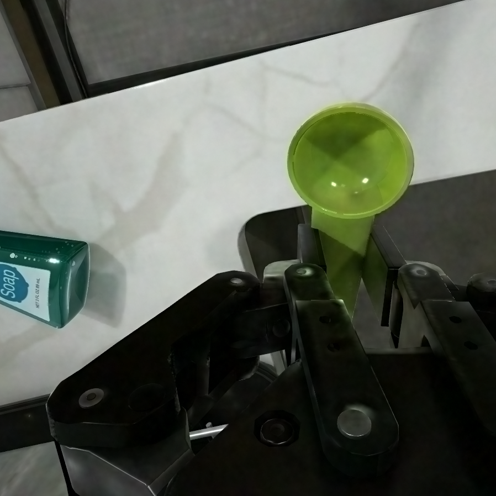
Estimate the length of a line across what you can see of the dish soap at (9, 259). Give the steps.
True size ~ 4.4 cm
Edge pixels: (0, 303), (16, 232)
Size in the image = sqrt((16 - 0)**2 + (303 - 232)**2) = 73 px
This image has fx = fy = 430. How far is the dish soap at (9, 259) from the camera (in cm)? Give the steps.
Distance from the camera = focal length * true size / size in the image = 430 * 4.4 / 73 = 25.9 cm
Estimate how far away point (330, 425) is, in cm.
6.8
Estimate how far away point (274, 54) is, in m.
0.220
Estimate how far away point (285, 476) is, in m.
0.066
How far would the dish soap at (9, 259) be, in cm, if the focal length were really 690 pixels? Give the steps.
Distance from the camera = focal length * true size / size in the image = 690 * 4.4 / 73 = 41.6 cm
